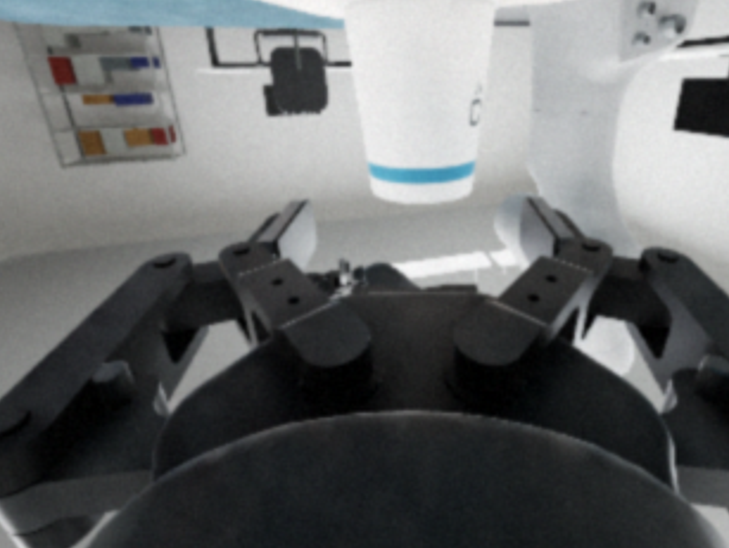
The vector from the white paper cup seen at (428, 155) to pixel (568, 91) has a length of 34.7 cm.
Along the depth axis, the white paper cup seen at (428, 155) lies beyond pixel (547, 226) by 3.5 cm.
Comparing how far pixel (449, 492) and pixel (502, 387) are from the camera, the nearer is pixel (449, 492).
